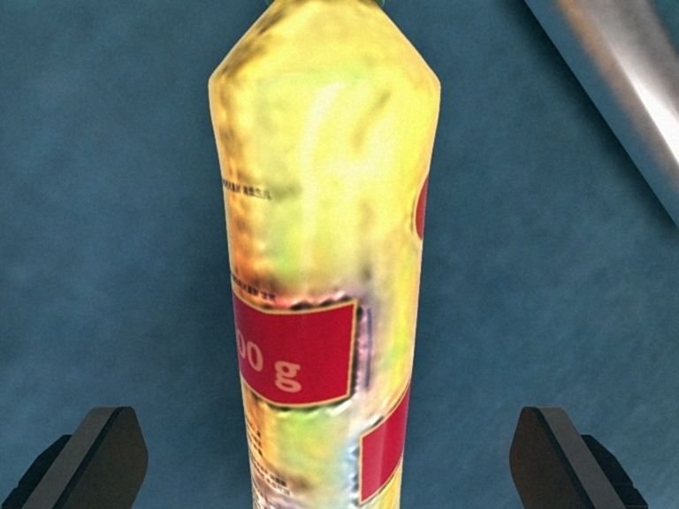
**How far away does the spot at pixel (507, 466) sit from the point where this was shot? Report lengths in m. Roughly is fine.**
0.24m

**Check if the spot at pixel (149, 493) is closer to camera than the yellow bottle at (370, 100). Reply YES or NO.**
NO

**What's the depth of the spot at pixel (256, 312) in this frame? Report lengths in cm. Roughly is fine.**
11cm

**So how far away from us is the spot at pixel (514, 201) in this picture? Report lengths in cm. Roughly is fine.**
17cm

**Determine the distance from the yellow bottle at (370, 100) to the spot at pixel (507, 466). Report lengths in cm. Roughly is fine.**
24cm

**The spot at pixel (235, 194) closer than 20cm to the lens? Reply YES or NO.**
YES

